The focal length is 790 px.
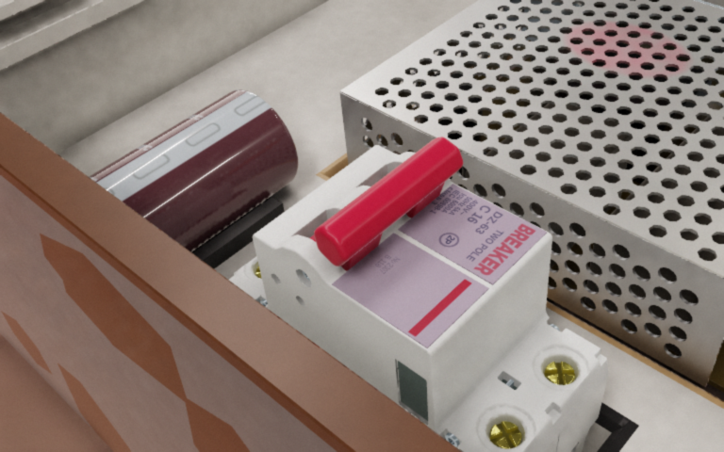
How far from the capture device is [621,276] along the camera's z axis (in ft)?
0.593

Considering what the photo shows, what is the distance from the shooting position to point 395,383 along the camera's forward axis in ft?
0.473

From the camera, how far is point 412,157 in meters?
0.146

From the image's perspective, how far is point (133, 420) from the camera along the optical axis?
0.176 metres

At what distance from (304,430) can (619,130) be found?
0.127 meters

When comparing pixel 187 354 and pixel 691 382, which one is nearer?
pixel 187 354

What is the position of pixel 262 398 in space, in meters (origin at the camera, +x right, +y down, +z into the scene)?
(-0.012, 0.022, 0.100)

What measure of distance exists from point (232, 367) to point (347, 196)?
6.0cm

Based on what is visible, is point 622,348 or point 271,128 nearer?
point 622,348

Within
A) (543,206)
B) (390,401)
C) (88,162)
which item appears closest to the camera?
(390,401)

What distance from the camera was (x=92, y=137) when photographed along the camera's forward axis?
257mm

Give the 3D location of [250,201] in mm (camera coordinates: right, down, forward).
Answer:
(-30, -7, 212)

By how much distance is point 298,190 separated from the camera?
23.1 centimetres

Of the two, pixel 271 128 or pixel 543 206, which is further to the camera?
pixel 271 128

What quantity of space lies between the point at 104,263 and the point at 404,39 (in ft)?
0.632

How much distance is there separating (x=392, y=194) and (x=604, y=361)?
0.180 ft

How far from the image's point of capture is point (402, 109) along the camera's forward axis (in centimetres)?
20.4

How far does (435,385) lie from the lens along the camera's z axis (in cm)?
13.5

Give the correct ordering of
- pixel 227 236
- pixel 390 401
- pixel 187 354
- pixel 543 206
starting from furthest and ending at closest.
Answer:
pixel 227 236 → pixel 543 206 → pixel 187 354 → pixel 390 401

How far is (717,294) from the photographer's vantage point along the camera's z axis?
0.521 ft

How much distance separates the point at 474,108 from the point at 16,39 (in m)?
0.126

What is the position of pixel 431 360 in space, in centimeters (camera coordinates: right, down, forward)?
(1.1, 2.2, 13.0)

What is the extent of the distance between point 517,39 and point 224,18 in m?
0.108
